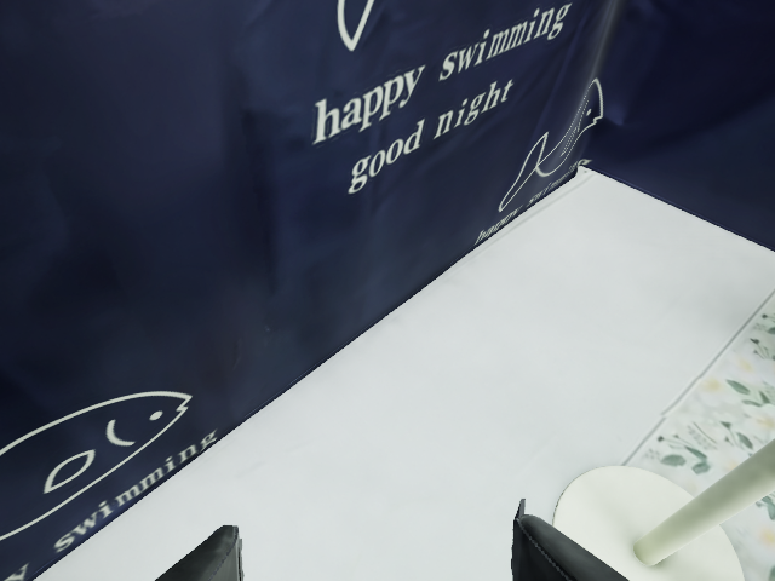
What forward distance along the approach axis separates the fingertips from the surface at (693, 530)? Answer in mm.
211 mm more.

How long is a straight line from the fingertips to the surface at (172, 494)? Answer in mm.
425 mm, roughly.

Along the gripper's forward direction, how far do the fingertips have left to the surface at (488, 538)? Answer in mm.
277 mm from the fingertips.

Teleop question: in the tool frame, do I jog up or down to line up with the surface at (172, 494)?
Move down.

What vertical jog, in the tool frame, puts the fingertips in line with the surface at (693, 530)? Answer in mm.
Move the gripper 176 mm down.

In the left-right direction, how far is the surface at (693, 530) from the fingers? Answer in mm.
Roughly 220 mm right.

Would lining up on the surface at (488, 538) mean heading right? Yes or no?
Yes.

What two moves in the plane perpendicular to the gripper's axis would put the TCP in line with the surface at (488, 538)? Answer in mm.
Shift 100 mm right and 240 mm down.

